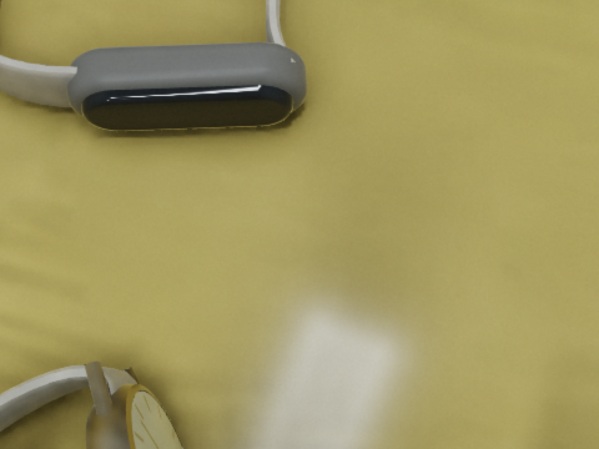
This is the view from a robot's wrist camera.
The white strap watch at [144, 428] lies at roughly 14.4 cm from the camera.
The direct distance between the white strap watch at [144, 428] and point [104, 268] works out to 4.4 cm.
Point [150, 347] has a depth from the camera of 17.2 cm.
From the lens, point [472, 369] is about 17.3 cm away.
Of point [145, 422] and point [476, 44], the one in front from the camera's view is point [145, 422].
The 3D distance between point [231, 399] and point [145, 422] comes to 2.7 cm.
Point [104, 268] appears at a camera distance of 17.6 cm.
